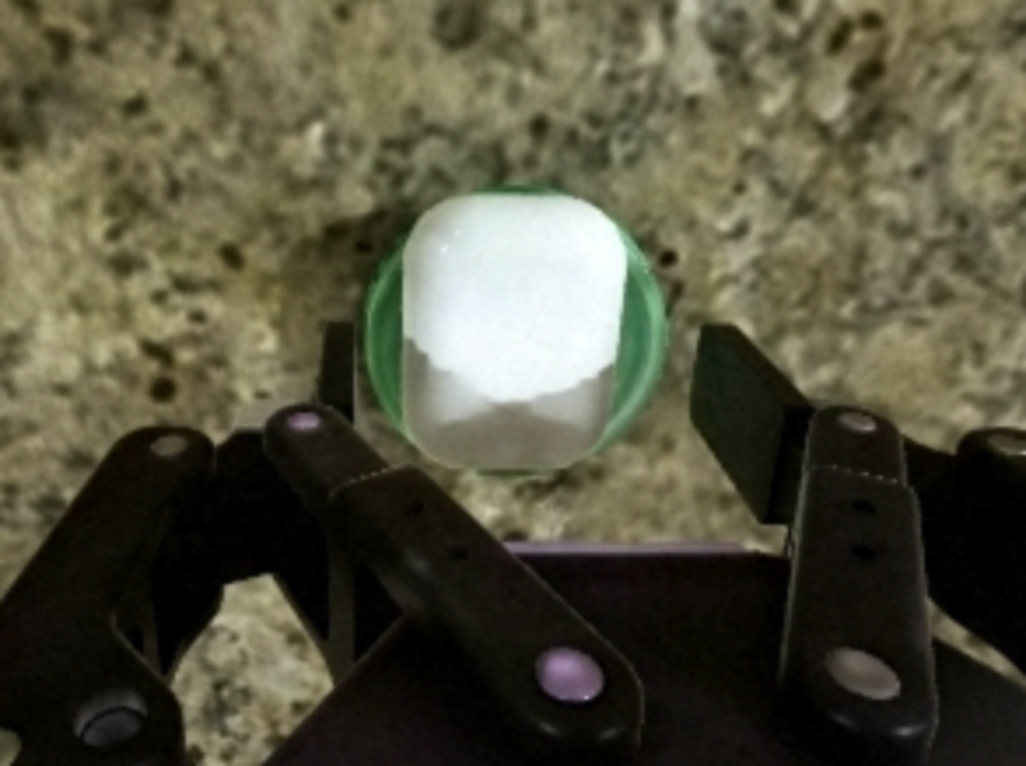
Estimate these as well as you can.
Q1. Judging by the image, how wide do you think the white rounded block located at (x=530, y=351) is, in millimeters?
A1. roughly 43 mm

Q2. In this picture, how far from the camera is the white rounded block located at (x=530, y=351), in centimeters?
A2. The depth is 16.2 cm.

